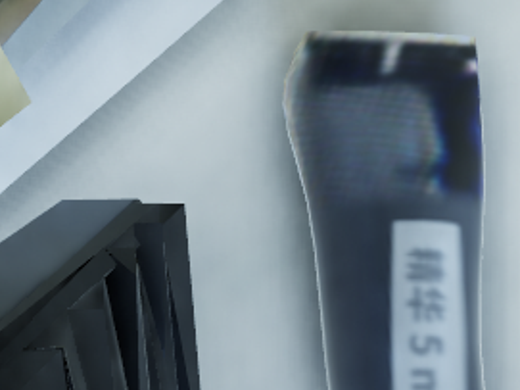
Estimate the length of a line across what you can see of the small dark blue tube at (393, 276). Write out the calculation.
Real span: about 2.0 cm
Edges: (317, 282), (481, 270)
Apparent span = sqrt((481 - 317)^2 + (282 - 270)^2) = 164 px
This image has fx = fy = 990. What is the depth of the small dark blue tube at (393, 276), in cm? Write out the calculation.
Depth = focal length * real span / apparent span = 990 * 2.0 / 164 = 12.1 cm
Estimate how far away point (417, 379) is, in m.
0.110
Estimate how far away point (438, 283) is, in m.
0.116
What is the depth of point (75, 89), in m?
0.125
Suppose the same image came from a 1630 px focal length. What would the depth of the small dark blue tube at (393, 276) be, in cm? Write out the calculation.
Depth = focal length * real span / apparent span = 1630 * 2.0 / 164 = 19.9 cm
